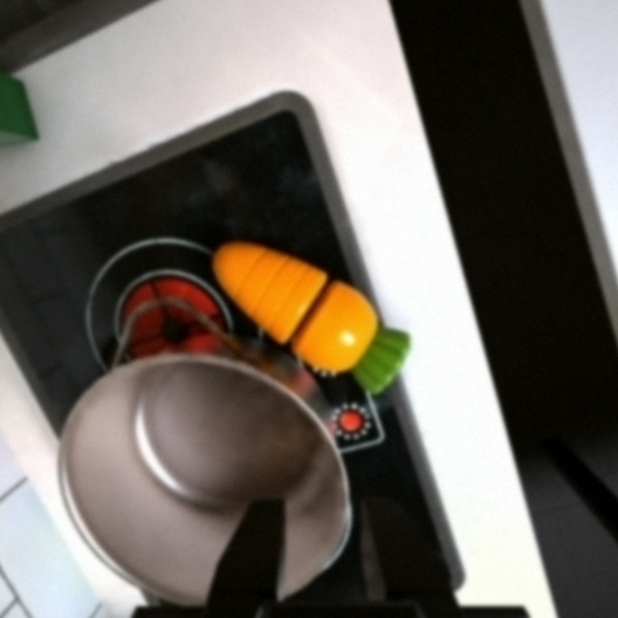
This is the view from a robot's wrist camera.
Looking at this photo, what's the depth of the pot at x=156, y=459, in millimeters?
Roughly 217 millimeters

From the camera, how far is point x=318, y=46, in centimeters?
Roughly 17.1 centimeters

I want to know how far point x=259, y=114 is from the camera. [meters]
Roughly 0.175 meters

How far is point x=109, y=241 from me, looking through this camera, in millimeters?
Roughly 194 millimeters

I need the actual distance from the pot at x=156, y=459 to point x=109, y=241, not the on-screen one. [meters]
Roughly 0.119 meters

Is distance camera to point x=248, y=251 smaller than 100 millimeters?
No

